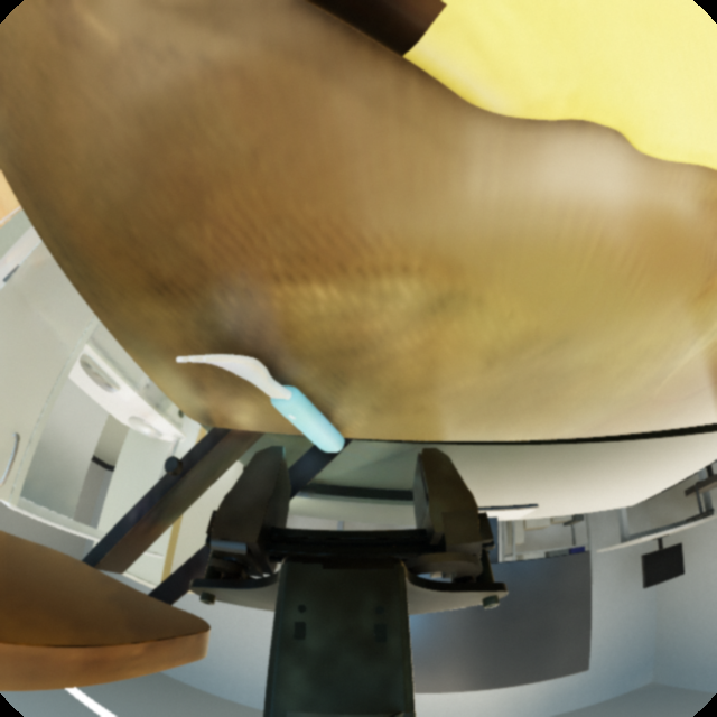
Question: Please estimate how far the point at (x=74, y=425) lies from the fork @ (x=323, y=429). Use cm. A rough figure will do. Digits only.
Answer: 112

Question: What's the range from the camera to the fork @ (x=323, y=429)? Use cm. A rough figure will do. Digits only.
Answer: 15

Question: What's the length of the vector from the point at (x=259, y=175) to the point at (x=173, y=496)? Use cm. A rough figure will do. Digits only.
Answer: 19

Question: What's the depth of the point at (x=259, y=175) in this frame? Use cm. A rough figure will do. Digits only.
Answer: 7

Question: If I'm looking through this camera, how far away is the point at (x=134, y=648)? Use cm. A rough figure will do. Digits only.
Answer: 6

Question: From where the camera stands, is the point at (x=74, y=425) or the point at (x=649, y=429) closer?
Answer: point at (x=649, y=429)

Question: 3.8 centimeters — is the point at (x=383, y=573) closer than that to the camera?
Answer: No.

